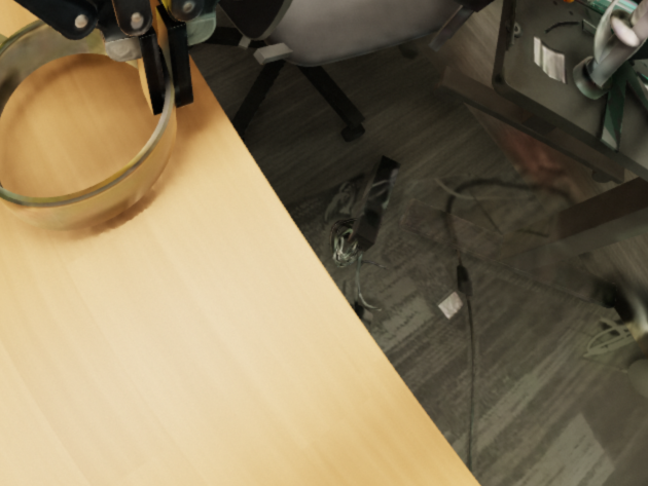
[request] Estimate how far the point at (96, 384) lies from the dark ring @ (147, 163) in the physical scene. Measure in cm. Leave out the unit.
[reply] 9.1
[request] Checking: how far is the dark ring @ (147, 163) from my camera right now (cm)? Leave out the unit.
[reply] 17.9
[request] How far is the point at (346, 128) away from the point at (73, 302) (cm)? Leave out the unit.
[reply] 104.6
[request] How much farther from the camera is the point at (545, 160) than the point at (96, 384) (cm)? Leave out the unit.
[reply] 120.1
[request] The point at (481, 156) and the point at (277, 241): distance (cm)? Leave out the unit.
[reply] 121.7
